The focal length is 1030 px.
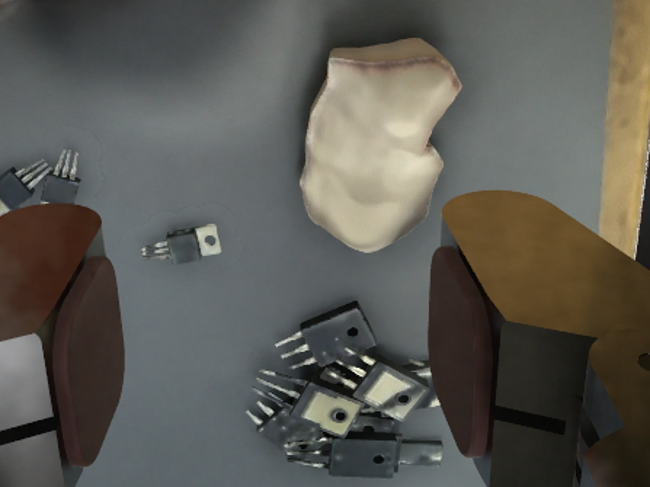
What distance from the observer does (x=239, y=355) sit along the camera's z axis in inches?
13.53

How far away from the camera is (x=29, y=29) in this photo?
0.291 meters

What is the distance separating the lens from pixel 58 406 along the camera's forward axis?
0.157 m

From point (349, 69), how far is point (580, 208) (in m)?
0.096

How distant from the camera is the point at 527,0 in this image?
11.59 inches

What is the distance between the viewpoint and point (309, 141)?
29.2 cm

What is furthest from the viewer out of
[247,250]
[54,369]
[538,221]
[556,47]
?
[247,250]

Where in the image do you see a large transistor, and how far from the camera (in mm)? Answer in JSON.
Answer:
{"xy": [323, 413], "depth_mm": 342}

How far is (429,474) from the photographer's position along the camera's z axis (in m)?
0.370

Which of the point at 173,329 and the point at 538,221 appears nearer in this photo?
the point at 538,221

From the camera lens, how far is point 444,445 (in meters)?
0.364

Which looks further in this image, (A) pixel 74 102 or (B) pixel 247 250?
(B) pixel 247 250

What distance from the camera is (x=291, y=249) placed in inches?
12.86

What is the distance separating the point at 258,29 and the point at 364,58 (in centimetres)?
3.7

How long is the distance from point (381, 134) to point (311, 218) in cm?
4.1

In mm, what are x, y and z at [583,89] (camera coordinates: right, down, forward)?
(76, -45, 307)

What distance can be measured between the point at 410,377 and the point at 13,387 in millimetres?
203

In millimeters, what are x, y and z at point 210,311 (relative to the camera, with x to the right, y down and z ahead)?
(-38, 22, 336)
